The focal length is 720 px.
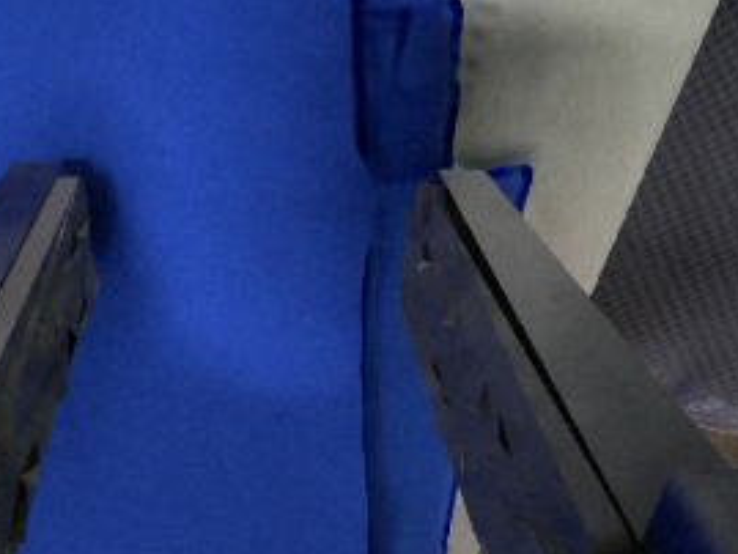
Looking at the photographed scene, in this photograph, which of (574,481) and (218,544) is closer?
(574,481)

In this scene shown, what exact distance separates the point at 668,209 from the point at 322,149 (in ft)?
0.920

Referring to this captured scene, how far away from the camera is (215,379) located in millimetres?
80

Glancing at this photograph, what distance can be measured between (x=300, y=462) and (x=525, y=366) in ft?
0.154

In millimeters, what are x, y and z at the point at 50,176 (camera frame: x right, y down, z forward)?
(-28, -9, 60)

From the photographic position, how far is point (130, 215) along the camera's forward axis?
0.072 meters

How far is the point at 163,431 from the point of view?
0.264ft

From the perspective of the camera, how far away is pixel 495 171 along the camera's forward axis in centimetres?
9.1

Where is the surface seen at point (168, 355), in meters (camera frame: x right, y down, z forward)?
(-0.022, 0.008, 0.077)

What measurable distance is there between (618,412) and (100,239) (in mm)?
52

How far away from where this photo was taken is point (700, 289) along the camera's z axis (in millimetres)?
341

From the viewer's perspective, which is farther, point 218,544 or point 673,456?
point 218,544

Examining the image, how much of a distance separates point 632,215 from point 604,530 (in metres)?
0.305

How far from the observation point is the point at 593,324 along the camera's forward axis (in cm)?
5.1

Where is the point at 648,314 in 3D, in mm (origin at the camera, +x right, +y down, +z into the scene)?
(122, 15, 344)

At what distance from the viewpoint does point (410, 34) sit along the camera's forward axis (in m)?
0.082

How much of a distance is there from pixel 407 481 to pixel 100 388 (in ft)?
0.153

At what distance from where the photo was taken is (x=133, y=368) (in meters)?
0.077

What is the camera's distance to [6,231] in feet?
0.171
